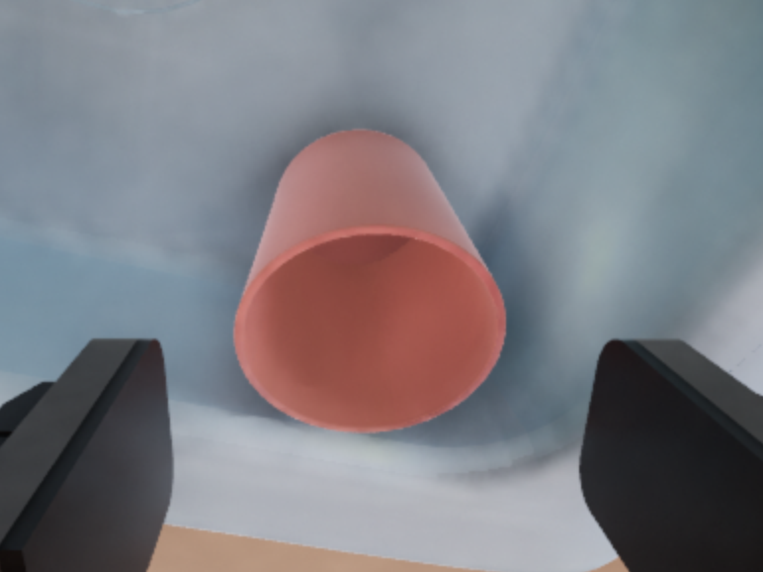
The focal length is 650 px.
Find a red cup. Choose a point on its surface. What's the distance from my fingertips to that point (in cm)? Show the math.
Where the fingertips would meet: pixel (382, 429), depth ≈ 7.5 cm
Red cup: pixel (418, 309), depth ≈ 13.3 cm
Ahead = object depth - fingertip depth = 13.3 - 7.5 = 5.8 cm
Right of the fingertips ≈ 1.4 cm
Down from the fingertips ≈ -1.6 cm
Straight-line distance = sqrt(ahead^2 + right^2 + down^2) = sqrt(5.8^2 + 1.4^2 + (-1.6)^2) = 6.2 cm
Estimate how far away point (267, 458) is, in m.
0.118
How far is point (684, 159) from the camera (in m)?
0.099
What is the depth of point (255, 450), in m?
0.117
